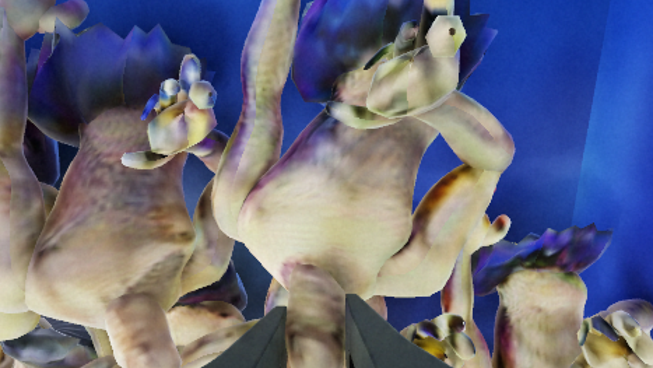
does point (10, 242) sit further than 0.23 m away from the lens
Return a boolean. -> false
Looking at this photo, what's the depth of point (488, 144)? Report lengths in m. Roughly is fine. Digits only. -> 0.09
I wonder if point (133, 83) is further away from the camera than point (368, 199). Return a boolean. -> true
